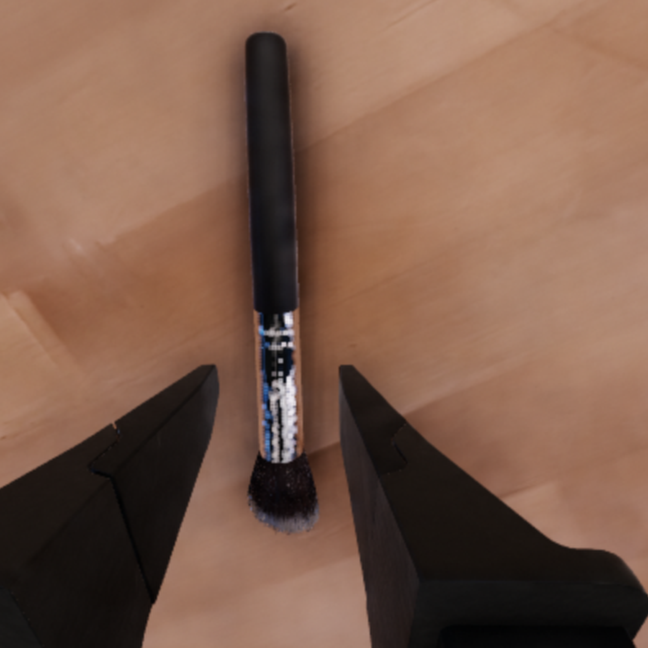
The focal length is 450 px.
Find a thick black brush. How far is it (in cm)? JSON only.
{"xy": [274, 501], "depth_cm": 13.4}
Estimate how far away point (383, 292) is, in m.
0.137
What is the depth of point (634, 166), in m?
0.127
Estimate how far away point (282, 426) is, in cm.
13.1
